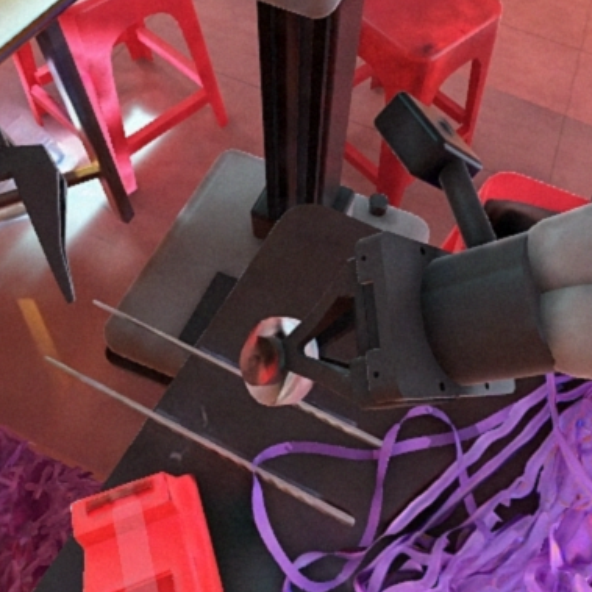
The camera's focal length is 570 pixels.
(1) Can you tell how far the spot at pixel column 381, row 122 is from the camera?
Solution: 264 mm
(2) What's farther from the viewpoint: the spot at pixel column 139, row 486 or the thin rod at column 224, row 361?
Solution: The thin rod at column 224, row 361
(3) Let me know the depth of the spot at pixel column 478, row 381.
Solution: 234 mm
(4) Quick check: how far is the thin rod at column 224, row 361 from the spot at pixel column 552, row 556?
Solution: 232 mm
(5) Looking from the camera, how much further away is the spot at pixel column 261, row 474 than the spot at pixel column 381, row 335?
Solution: 159 mm
